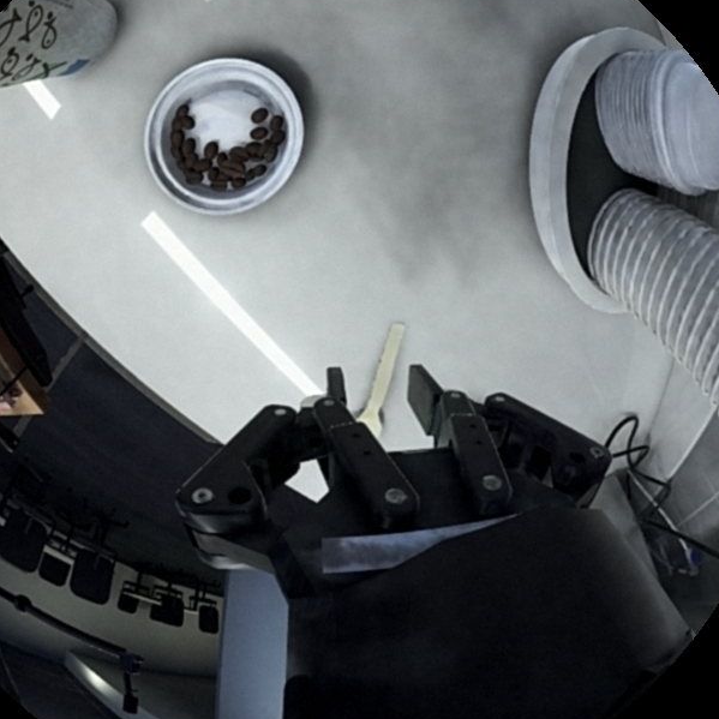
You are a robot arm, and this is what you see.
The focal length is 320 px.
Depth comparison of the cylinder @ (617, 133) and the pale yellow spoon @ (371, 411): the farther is the pale yellow spoon.
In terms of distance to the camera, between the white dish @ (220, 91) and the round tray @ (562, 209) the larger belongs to the round tray.
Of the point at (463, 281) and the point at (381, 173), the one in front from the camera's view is the point at (381, 173).
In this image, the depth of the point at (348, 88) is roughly 0.138 metres.
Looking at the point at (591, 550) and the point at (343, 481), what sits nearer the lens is the point at (591, 550).
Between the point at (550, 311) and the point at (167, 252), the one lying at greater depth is the point at (550, 311).
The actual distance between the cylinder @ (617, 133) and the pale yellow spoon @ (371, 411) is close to 0.300 metres.
